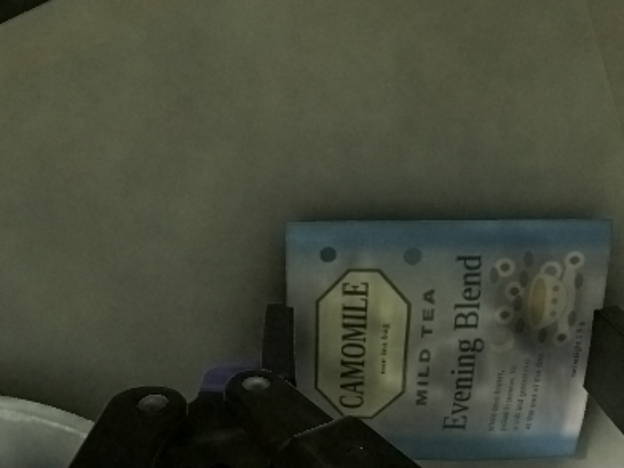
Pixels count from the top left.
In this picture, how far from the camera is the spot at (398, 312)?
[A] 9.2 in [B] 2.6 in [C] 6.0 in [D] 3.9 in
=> [C] 6.0 in
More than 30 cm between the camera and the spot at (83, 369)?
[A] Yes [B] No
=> [B] No
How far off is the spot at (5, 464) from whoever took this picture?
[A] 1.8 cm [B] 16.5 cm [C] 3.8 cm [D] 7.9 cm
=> [B] 16.5 cm
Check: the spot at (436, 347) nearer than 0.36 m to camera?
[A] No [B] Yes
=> [B] Yes
